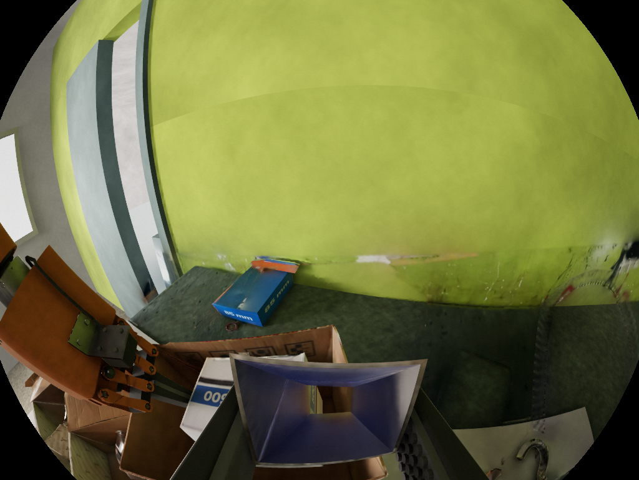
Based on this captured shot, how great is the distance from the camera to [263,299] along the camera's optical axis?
24.86 inches

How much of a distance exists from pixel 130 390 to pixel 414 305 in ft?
2.336

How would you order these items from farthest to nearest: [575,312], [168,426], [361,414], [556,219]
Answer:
1. [575,312]
2. [556,219]
3. [168,426]
4. [361,414]

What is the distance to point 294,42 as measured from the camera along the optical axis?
0.463 meters

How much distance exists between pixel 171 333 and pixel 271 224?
46.4 cm

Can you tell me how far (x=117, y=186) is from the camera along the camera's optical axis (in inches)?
38.64

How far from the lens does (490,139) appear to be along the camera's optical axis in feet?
1.433

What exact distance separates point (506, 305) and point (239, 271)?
0.983 m

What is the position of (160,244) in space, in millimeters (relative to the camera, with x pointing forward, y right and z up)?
(953, -768, -23)

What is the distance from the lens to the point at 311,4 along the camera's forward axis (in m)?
0.398

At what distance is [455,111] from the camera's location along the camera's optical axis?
1.440ft

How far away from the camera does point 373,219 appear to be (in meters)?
0.623

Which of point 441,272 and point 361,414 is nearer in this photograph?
point 361,414

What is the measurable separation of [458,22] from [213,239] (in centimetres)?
104.3

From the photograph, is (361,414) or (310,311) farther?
(310,311)

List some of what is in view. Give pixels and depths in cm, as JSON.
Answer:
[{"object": "blue box", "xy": [260, 280], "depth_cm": 70.9}]

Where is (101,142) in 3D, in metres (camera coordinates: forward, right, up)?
(0.810, -1.193, 0.531)

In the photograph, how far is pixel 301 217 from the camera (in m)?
0.684
